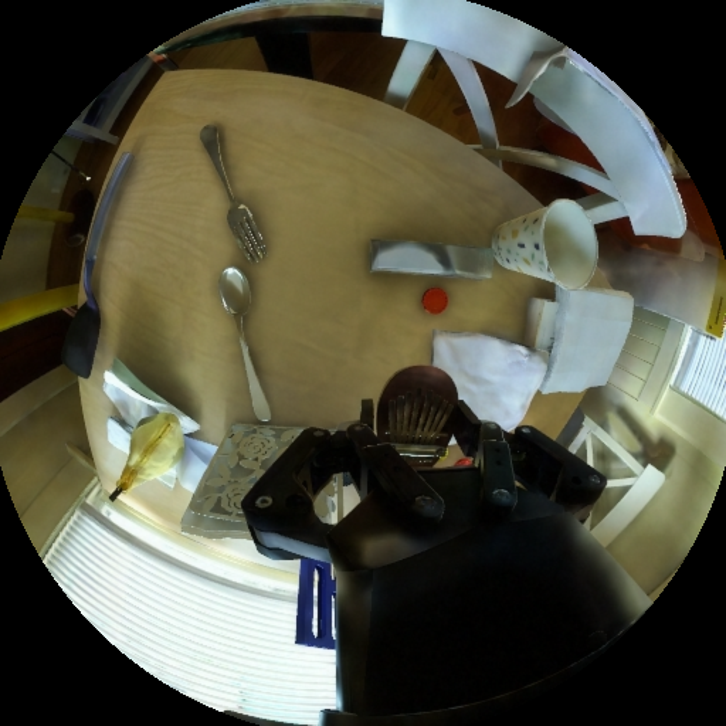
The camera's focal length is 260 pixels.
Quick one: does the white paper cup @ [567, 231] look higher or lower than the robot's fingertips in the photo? higher
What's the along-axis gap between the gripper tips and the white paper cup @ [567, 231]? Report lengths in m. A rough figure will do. 0.07 meters
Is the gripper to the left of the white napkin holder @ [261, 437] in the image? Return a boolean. false
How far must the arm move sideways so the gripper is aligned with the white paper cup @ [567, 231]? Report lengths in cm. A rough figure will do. 19 centimeters right
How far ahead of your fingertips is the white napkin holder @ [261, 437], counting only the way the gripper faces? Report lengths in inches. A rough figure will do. 4 inches
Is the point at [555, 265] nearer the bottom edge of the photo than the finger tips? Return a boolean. false
